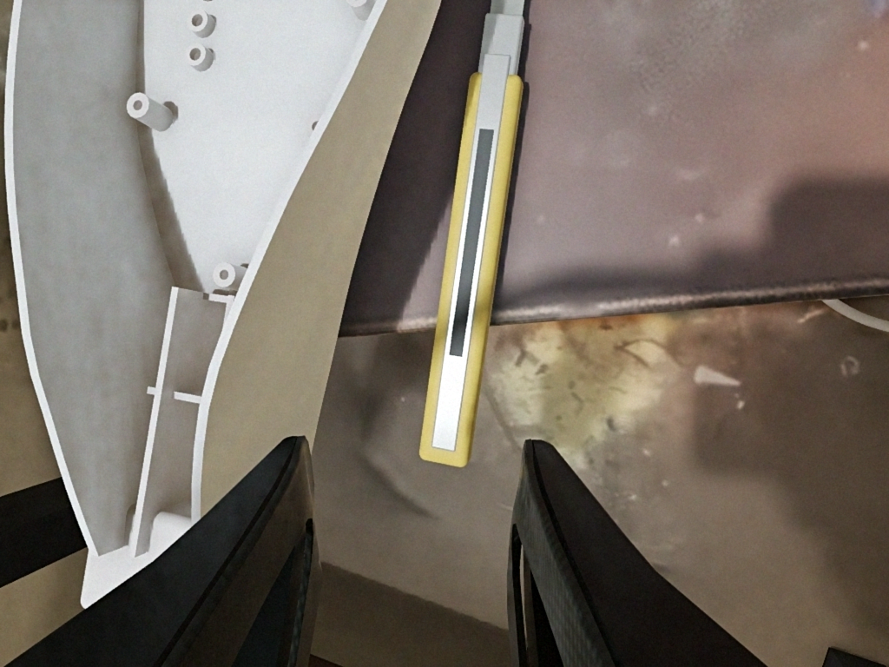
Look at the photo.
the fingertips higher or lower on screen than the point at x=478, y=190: Lower.
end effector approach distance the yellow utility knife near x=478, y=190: 0.082 metres.
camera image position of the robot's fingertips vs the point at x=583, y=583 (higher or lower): Higher.
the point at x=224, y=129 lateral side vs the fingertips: Left.
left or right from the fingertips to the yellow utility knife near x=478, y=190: Right.
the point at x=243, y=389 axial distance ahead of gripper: 0.032 metres.
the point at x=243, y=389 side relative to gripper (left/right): Left.
